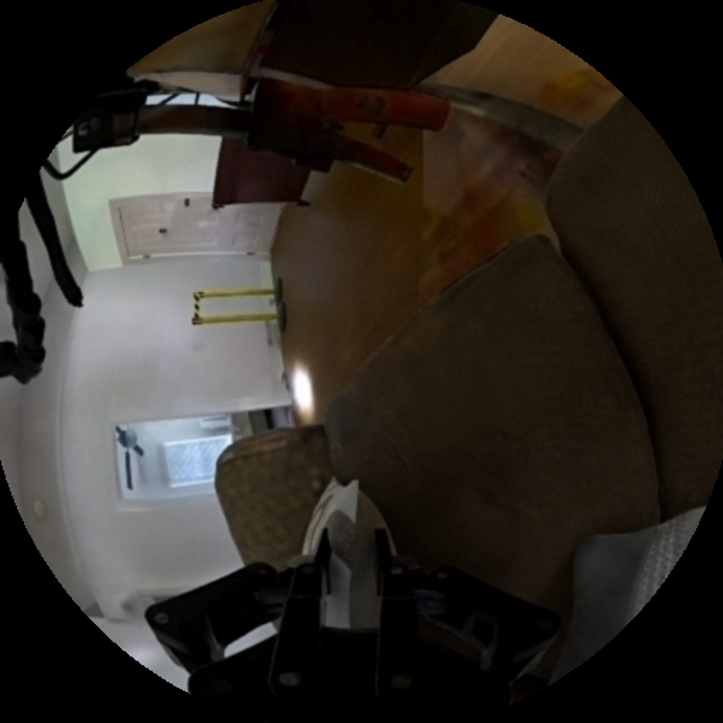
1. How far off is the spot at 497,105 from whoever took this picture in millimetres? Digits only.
388
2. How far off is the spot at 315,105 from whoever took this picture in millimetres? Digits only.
94
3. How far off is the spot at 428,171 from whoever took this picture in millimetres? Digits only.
789
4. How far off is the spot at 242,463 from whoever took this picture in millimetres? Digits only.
483
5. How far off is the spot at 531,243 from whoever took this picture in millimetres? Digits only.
176
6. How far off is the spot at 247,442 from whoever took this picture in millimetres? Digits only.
525
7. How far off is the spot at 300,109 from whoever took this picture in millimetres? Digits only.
93
